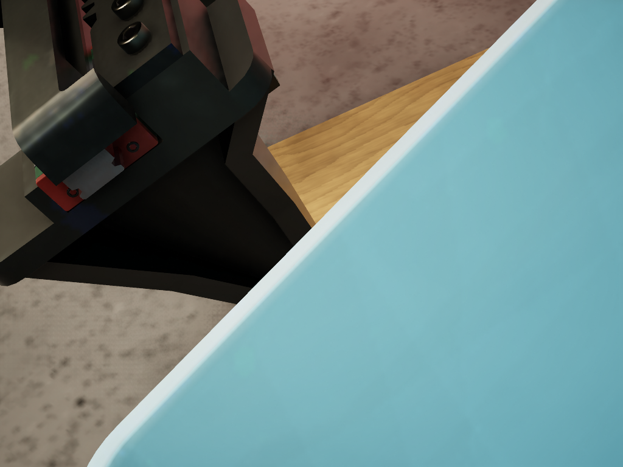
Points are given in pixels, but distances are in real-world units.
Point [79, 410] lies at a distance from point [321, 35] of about 13 cm.
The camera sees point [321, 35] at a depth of 44 cm.
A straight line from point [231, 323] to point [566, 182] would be 6 cm long.
